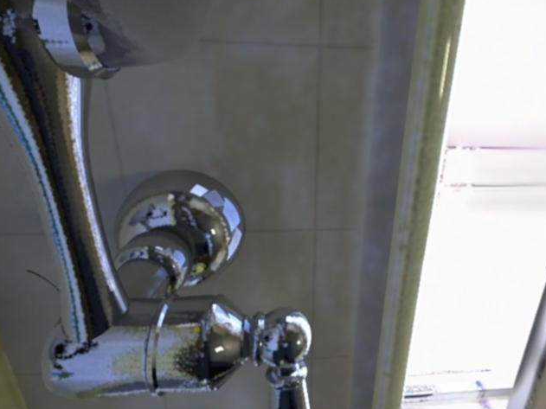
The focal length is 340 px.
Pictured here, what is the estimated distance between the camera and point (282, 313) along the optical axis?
12.5cm

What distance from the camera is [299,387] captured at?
0.13 meters

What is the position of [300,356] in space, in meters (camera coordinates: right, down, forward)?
(0.011, 0.053, 0.120)

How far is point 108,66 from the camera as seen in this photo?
89 millimetres

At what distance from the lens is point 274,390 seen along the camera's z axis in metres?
0.13

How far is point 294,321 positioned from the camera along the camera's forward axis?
12.2 cm

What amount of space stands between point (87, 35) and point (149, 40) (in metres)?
0.05

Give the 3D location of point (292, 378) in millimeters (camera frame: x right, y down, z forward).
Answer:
(8, 62, 125)

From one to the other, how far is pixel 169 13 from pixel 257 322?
112mm

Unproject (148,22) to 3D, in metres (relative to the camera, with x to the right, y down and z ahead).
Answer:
(-0.010, -0.015, 0.029)

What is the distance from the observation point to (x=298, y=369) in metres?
0.13

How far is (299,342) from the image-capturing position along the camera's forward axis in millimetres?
119

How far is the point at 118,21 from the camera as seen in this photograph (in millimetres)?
30

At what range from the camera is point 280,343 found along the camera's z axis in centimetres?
11.8
